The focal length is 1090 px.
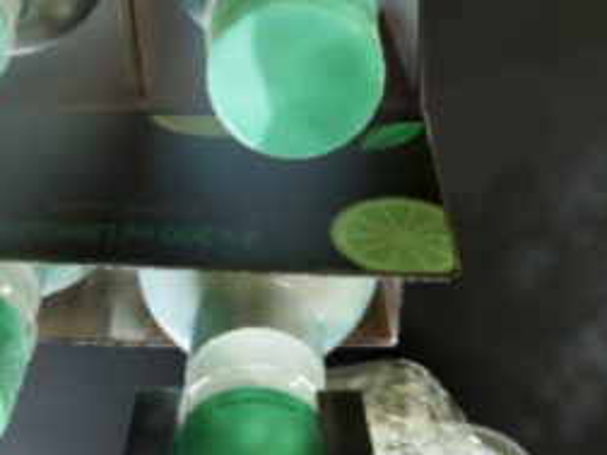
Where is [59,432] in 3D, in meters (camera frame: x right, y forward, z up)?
(-0.091, 0.399, -0.076)

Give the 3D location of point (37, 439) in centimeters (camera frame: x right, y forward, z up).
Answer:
(-10.0, 40.1, -7.9)

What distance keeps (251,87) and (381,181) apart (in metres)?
0.046

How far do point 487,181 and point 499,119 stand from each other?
22 millimetres

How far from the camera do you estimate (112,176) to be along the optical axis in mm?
187

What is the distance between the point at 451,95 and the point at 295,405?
18.9cm

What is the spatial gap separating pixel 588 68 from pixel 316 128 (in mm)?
202

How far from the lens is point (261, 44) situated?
0.486 feet

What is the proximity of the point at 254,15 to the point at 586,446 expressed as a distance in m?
0.311

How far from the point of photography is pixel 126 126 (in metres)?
0.203

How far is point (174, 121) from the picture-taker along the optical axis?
20.5cm

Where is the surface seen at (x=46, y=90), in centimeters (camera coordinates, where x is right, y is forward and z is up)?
(-5.1, 21.6, 2.7)

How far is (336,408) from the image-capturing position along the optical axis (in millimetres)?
168

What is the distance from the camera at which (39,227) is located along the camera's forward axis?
17.2 cm

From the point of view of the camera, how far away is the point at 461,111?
13.40 inches

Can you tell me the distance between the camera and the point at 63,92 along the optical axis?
21.5 centimetres

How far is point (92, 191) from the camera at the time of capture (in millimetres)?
182
